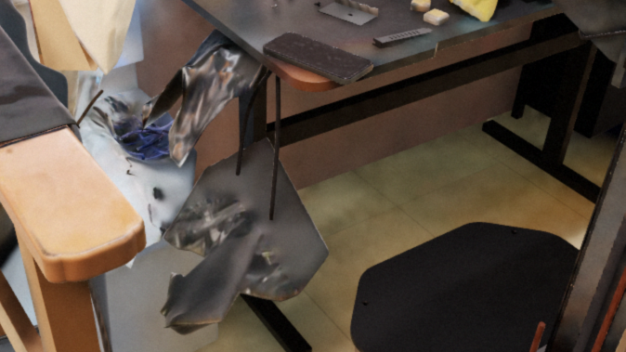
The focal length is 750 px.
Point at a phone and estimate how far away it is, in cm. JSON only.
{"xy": [282, 46], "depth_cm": 117.9}
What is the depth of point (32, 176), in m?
0.646
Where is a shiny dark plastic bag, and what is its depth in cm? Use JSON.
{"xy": [213, 75], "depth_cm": 125.2}
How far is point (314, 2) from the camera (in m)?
1.349
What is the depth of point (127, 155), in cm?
140.4
